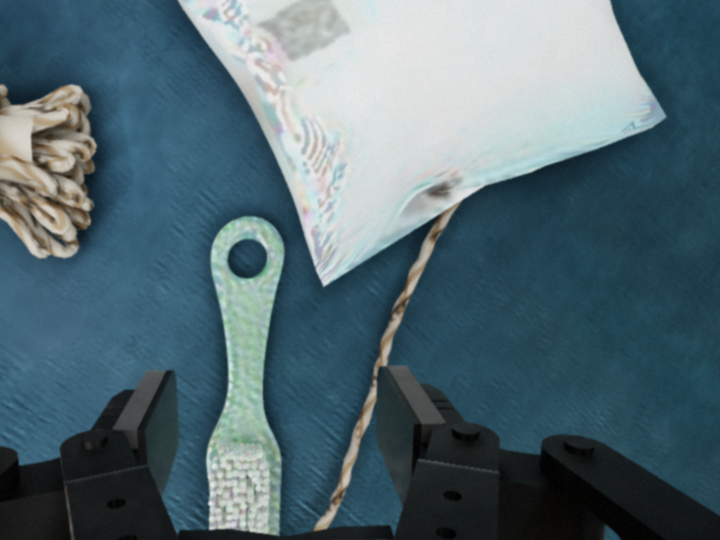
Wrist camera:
[INFO] horizontal and vertical gripper correction for the green brush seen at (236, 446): Left: 0.016 m, down: 0.058 m.
[INFO] point (288, 95) left/right from fingers: Right: 0.005 m.
[INFO] point (308, 157) relative to gripper: Right: 0.012 m, up: 0.062 m, forward: 0.067 m.
[INFO] the green brush z-depth: 0.258 m.
